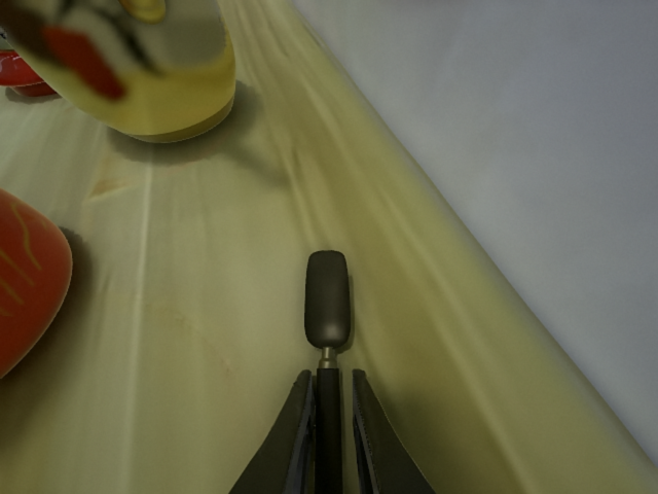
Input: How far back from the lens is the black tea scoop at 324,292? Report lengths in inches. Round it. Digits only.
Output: 4
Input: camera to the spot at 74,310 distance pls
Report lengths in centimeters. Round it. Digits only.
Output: 11
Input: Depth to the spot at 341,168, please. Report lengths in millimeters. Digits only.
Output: 152
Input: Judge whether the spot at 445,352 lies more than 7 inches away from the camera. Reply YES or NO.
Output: NO
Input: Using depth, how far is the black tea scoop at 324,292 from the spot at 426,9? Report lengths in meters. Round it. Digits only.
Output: 0.15
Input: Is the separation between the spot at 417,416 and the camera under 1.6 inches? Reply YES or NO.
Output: NO
